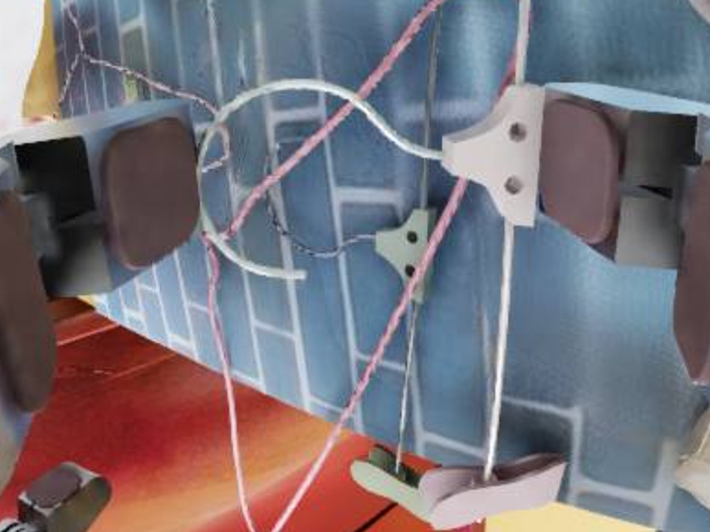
**Distance from camera: which is greater, the point at x=120, y=61 or the pink wire hanger at pixel x=426, y=259?**
the point at x=120, y=61

**Compare the depth of the point at x=287, y=314 and the point at x=366, y=85. Which is farther?**
the point at x=287, y=314

**Could you work out the distance between the pink wire hanger at pixel x=426, y=259 and the point at x=287, y=314?**
11.0 cm

**Which has more distance from the camera: the point at x=637, y=382 or the point at x=391, y=404?**
the point at x=391, y=404

**If I'm looking through this camera, how far away is the point at x=332, y=496?**
95.8 cm

**What's the range from the camera to the point at x=404, y=19?**
19.7 cm

